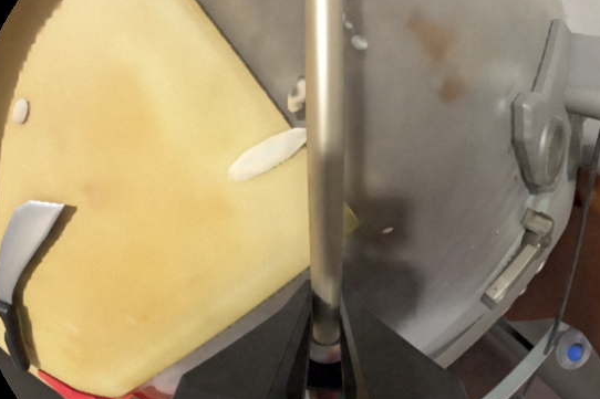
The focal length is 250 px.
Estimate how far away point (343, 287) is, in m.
0.095
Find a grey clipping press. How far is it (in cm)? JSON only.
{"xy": [536, 134], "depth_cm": 21.1}
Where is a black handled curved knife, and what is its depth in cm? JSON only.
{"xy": [47, 216], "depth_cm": 8.4}
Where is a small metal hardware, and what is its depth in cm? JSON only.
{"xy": [535, 227], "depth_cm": 29.3}
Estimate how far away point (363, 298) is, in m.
0.236
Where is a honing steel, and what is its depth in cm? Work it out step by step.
Pixel: (322, 189)
Edge pixels: (306, 139), (344, 139)
Apparent span = 344 - 306 = 38 px
Physical span: about 1.2 cm
Depth = focal length * physical span / apparent span = 250 * 1.2 / 38 = 7.9 cm
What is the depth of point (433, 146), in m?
0.200
